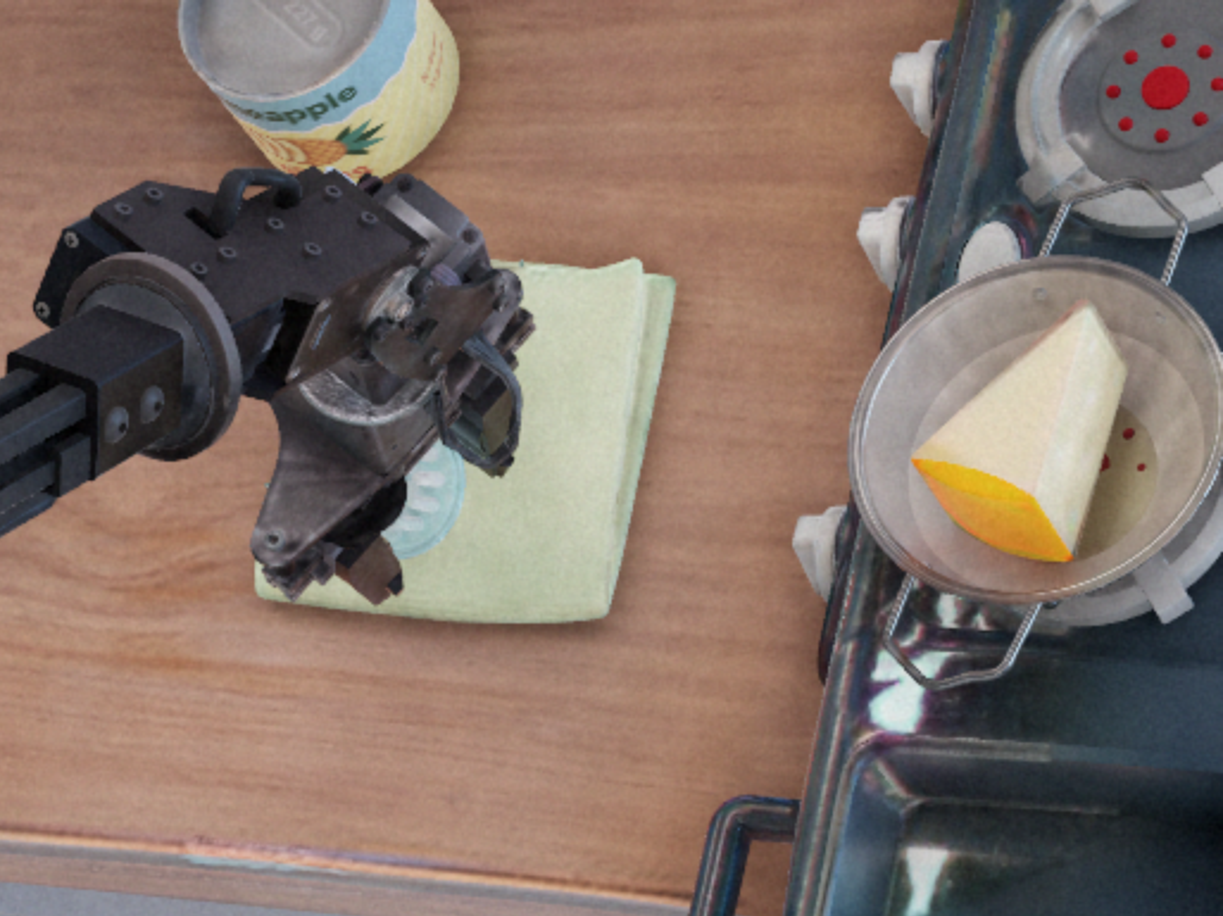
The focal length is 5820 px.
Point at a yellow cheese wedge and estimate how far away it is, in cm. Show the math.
Location: (1017, 441)
Endpoints: (965, 532), (1122, 386)
Apparent span = sqrt((1122 - 965)^2 + (532 - 386)^2) = 214 px
Physical span ≈ 5.5 cm
Depth = focal length * physical span / apparent span = 5820 * 5.5 / 214 = 149.6 cm
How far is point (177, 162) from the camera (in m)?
1.697
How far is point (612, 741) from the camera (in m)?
1.565
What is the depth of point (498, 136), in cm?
165.9
